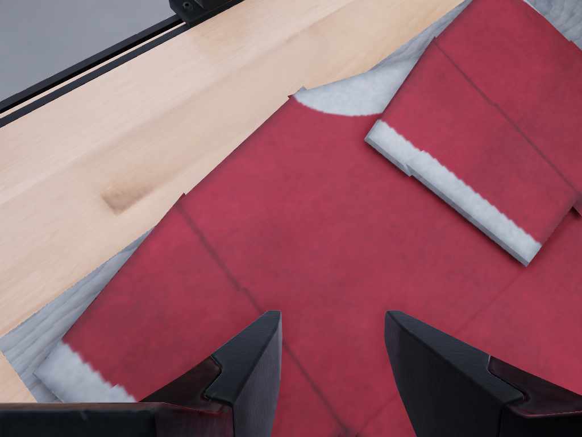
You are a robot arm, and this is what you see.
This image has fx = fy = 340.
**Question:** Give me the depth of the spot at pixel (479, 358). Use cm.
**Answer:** 6.7 centimetres

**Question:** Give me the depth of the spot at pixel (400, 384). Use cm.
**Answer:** 8.8 centimetres

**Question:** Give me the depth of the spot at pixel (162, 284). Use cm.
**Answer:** 13.4 centimetres

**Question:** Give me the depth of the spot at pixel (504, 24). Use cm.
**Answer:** 20.4 centimetres

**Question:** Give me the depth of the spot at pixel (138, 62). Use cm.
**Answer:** 25.7 centimetres

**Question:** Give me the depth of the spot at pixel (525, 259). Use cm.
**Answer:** 15.7 centimetres

